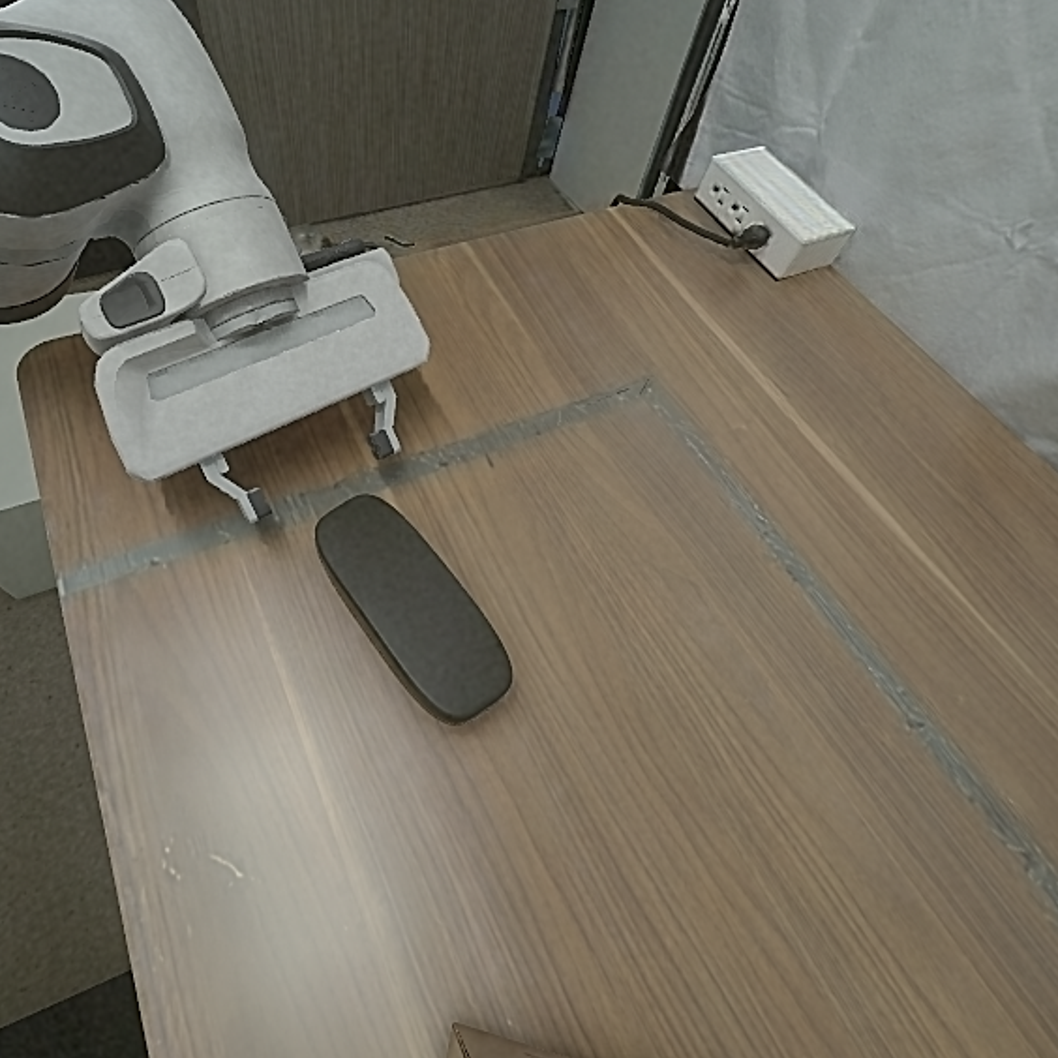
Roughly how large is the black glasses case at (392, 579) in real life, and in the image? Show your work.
Actual span: about 15.9 cm
Opposite edges: (339, 504), (486, 710)
Span in pixels = sqrt((486 - 339)^2 + (710 - 504)^2) = 253 px
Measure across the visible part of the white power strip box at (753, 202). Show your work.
Actual span: about 15.4 cm
Opposite edges: (709, 163), (825, 266)
Span in pixels = sqrt((825 - 709)^2 + (266 - 163)^2) = 155 px
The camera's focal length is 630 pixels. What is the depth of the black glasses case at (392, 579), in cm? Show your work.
Distance = focal length * actual span / span in pixels = 630 * 15.9 / 253 = 39.6 cm
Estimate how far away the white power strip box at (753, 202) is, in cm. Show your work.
Distance = focal length * actual span / span in pixels = 630 * 15.4 / 155 = 62.6 cm
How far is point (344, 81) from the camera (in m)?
1.613
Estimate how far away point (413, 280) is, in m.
0.568
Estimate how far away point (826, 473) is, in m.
0.497
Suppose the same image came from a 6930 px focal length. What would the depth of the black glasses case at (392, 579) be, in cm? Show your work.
Distance = focal length * actual span / span in pixels = 6930 * 15.9 / 253 = 435.5 cm
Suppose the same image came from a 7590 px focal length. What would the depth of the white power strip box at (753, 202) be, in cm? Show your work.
Distance = focal length * actual span / span in pixels = 7590 * 15.4 / 155 = 754.1 cm
